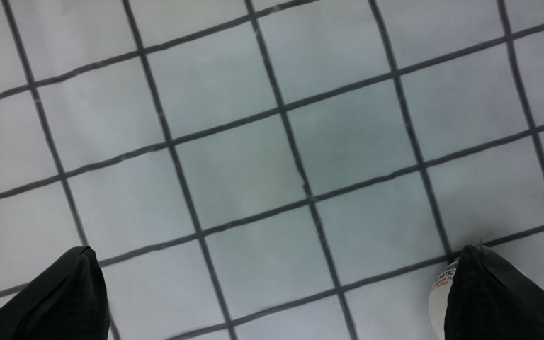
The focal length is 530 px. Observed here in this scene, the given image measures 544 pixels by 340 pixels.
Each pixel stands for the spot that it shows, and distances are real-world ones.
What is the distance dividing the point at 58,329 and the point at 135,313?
5.72 inches

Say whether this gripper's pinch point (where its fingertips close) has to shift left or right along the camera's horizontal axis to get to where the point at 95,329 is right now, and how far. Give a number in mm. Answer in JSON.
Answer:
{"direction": "left", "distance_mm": 35}

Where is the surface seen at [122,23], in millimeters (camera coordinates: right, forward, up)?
(-61, 220, 60)

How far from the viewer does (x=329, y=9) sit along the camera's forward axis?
0.217 metres

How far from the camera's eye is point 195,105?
220mm

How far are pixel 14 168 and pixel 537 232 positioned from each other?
219 mm

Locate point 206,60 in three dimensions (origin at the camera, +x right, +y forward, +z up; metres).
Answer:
(-0.027, 0.220, 0.045)

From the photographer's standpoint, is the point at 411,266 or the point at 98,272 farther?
the point at 411,266

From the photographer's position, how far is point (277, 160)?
8.71 inches

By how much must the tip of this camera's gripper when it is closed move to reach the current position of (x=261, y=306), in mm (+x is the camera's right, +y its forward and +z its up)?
(-7, 116, -35)

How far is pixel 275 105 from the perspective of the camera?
0.716 ft

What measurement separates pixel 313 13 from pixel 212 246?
10.4 centimetres

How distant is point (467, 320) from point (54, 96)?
185 millimetres

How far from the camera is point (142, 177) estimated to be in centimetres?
21.8

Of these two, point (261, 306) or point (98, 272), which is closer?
point (98, 272)

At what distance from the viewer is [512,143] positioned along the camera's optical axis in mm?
220

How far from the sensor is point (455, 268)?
7.92 inches

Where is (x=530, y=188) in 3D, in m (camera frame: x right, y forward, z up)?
(0.107, 0.221, -0.008)

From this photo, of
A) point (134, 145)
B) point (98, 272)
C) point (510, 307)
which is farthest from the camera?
point (134, 145)

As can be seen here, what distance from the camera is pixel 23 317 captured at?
0.254ft

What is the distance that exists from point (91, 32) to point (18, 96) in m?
0.040

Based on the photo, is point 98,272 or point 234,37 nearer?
point 98,272

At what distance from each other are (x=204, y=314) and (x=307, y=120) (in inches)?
3.59

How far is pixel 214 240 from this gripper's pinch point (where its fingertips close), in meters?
0.116

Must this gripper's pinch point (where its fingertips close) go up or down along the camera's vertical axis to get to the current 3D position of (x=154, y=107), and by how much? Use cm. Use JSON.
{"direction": "up", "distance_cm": 4.7}

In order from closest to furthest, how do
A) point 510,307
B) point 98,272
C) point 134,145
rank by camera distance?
point 510,307
point 98,272
point 134,145

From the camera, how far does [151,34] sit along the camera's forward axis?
0.220m
